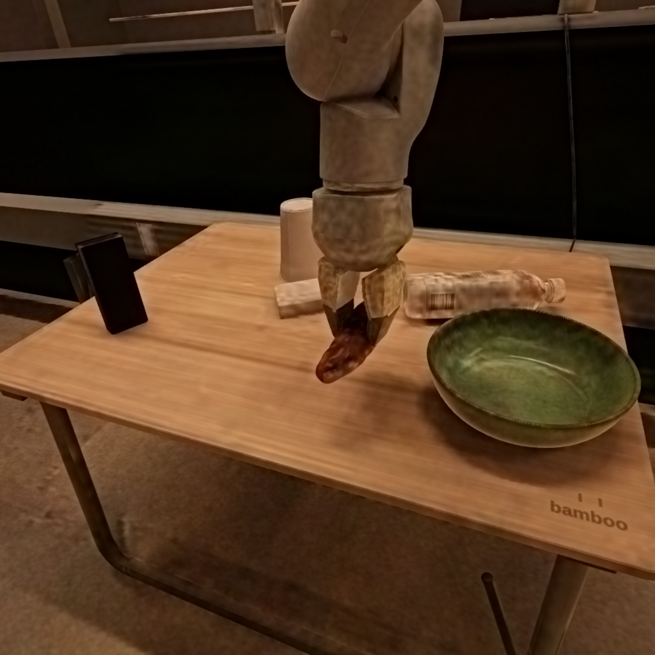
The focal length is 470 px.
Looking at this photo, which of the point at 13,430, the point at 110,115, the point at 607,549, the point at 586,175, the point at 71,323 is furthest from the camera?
the point at 110,115

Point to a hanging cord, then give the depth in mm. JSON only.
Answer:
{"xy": [574, 229], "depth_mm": 928}

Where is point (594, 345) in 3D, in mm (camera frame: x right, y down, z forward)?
(291, 19, 508)

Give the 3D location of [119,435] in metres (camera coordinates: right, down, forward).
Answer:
(-0.511, 0.266, 1.142)

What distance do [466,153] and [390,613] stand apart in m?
0.884

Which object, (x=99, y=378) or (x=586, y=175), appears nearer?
(x=99, y=378)

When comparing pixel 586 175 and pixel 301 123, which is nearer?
pixel 586 175

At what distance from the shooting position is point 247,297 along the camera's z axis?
0.755 meters

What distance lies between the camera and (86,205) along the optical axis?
133.2cm

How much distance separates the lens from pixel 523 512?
0.398 m

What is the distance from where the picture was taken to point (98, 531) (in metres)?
0.801

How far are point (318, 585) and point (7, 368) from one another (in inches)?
23.53

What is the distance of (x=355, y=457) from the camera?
0.460 meters

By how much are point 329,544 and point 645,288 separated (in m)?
0.743

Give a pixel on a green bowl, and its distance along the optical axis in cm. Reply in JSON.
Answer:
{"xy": [483, 383], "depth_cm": 52.3}

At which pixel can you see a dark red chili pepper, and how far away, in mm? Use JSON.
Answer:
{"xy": [349, 348], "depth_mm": 456}

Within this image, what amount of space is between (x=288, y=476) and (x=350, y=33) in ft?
2.859

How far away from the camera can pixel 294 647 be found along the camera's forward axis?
2.342ft

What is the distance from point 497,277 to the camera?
63.0 centimetres

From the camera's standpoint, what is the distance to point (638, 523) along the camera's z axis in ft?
1.259
